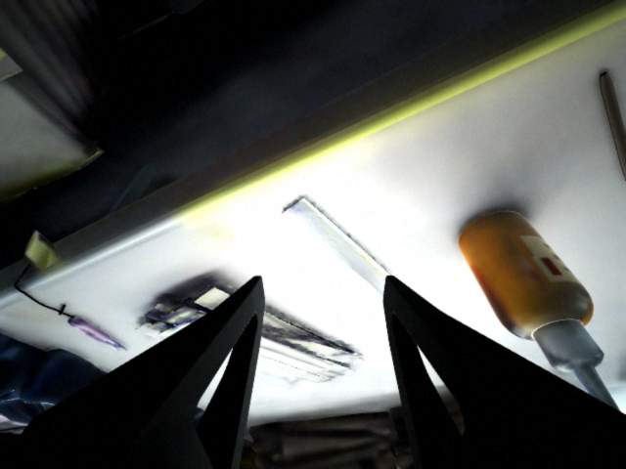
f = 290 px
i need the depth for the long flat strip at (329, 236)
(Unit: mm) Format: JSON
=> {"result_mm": 295}
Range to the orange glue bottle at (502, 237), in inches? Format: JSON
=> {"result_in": 10.0}
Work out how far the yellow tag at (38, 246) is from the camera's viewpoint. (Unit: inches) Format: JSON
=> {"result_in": 12.7}
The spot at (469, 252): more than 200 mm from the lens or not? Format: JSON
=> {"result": true}
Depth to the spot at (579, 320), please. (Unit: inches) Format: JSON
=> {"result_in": 8.4}
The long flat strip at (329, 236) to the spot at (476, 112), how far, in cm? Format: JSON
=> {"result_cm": 16.2}
